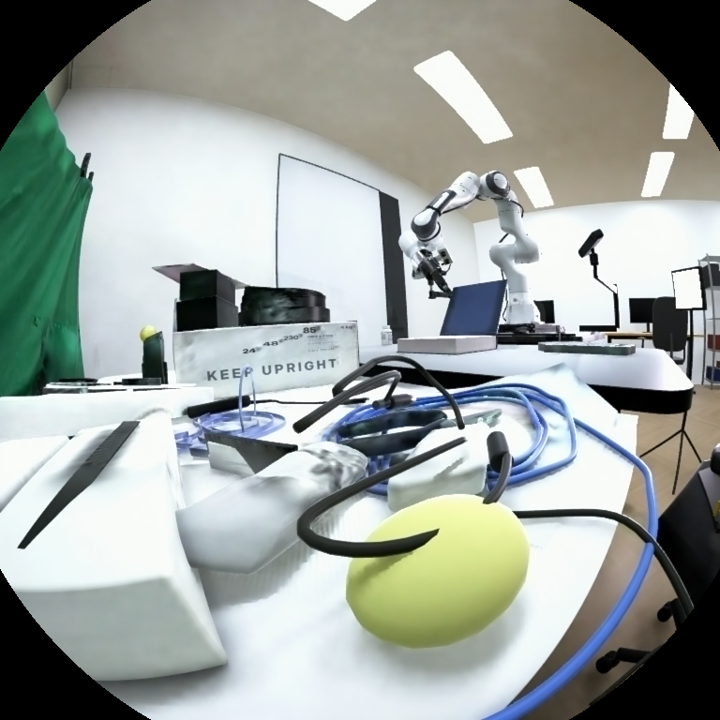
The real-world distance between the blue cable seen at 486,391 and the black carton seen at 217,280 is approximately 554 millimeters.
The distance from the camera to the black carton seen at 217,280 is 552 millimeters.
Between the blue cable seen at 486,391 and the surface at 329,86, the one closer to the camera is the blue cable seen at 486,391.
